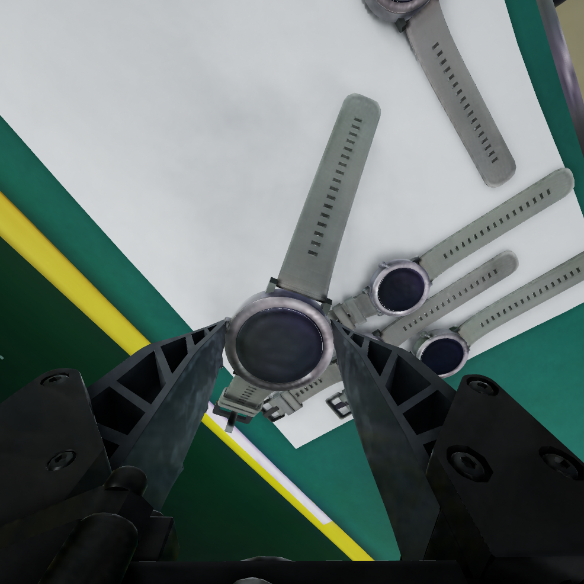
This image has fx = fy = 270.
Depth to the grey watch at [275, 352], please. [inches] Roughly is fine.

Approximately 5 in.

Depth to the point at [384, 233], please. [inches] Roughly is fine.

Approximately 8 in.

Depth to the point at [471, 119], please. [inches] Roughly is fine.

Approximately 7 in.

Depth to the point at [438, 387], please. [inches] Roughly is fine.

Approximately 3 in.

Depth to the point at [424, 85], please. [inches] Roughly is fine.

Approximately 7 in.

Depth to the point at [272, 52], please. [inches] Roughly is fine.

Approximately 7 in.

